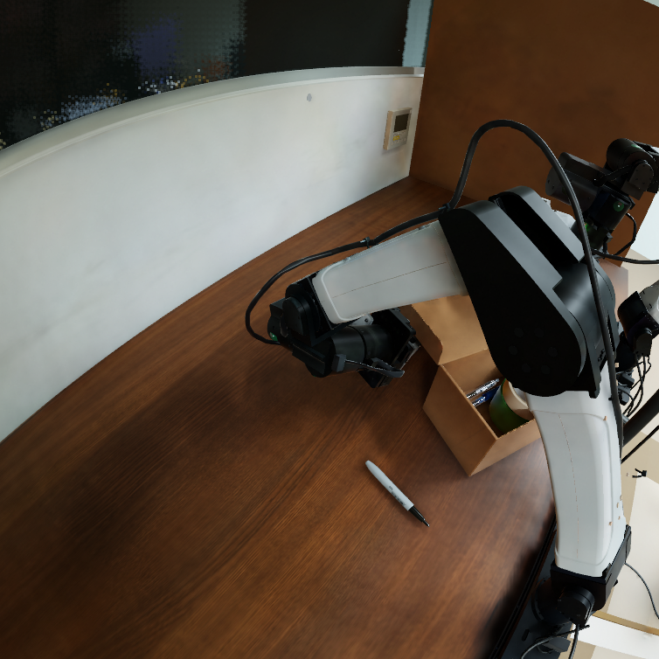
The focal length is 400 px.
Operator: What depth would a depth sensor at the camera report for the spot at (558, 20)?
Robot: 72.1 cm
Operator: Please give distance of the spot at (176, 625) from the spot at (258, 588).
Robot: 10.9 cm
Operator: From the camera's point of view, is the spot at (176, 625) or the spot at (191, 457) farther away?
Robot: the spot at (191, 457)
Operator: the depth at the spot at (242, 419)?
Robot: 56.3 cm
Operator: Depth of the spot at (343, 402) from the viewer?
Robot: 59.7 cm
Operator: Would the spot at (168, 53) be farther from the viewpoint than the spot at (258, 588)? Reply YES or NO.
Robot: YES
